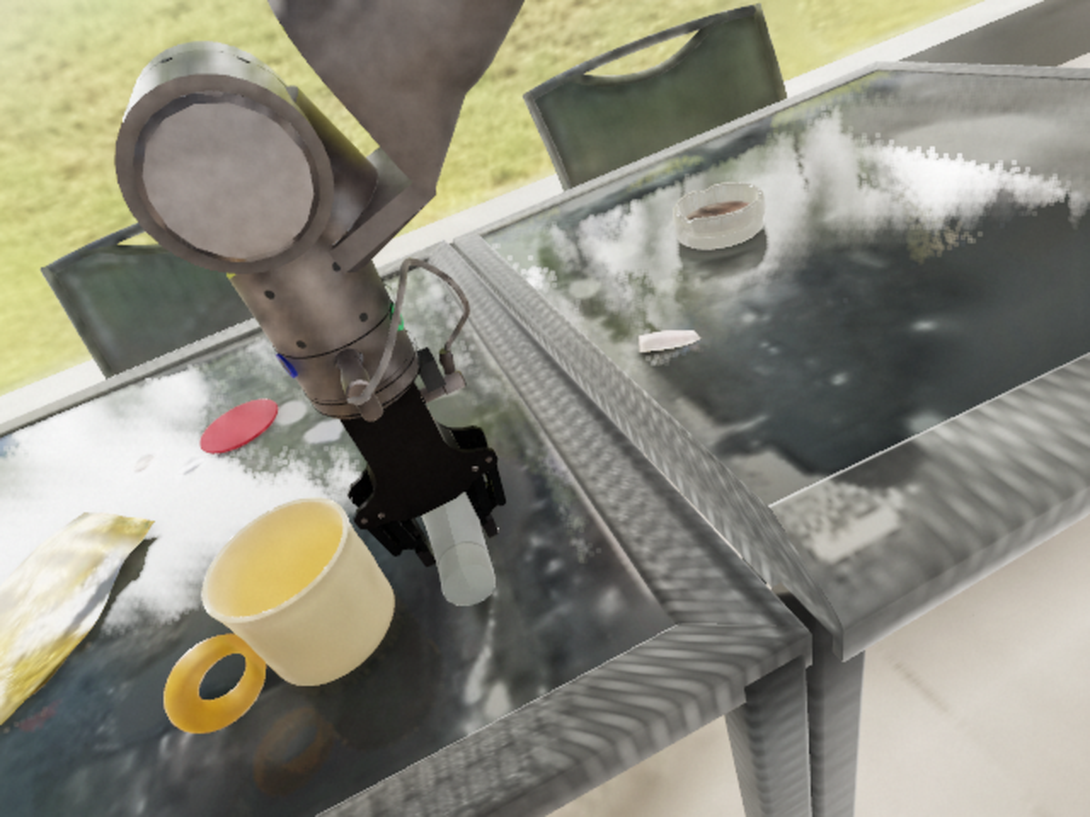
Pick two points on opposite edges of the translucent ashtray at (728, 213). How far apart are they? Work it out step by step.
True size: about 10.3 cm
Edge pixels: (673, 225), (766, 206)
Apparent size = sqrt((766 - 673)^2 + (225 - 206)^2) = 95 px
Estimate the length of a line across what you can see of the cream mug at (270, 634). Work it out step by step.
True size: about 9.9 cm
Edge pixels: (226, 544), (296, 685)
Apparent size = sqrt((296 - 226)^2 + (685 - 544)^2) = 157 px
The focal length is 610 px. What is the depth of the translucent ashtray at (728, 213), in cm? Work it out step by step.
Depth = focal length * true size / apparent size = 610 * 10.3 / 95 = 66.1 cm
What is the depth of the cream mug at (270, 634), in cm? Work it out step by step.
Depth = focal length * true size / apparent size = 610 * 9.9 / 157 = 38.5 cm
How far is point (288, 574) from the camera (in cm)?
43.0
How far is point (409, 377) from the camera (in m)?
0.298
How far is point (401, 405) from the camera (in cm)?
32.1
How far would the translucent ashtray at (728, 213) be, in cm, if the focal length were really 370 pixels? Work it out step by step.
Depth = focal length * true size / apparent size = 370 * 10.3 / 95 = 40.1 cm
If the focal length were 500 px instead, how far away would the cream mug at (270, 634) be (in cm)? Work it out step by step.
Depth = focal length * true size / apparent size = 500 * 9.9 / 157 = 31.5 cm
